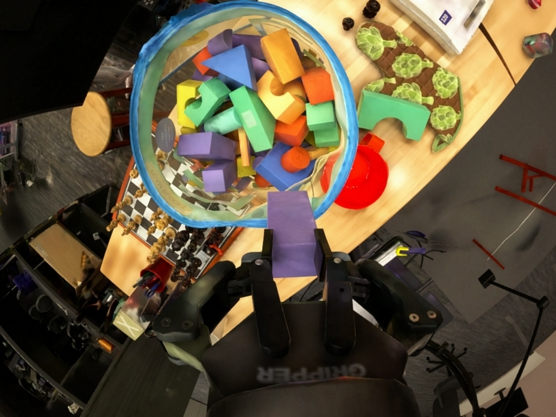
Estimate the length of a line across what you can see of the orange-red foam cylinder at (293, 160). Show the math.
Real size ≈ 4.6 cm
Endpoints: (282, 166), (308, 153)
Size in the image = sqrt((308 - 282)^2 + (166 - 153)^2) = 29 px
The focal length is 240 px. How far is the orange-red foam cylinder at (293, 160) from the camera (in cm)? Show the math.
Distance = focal length * real size / size in the image = 240 * 4.6 / 29 = 38.1 cm
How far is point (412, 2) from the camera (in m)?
0.315
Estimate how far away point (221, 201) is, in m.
0.363
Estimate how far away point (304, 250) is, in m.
0.168
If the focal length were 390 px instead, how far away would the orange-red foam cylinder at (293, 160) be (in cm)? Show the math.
Distance = focal length * real size / size in the image = 390 * 4.6 / 29 = 61.9 cm
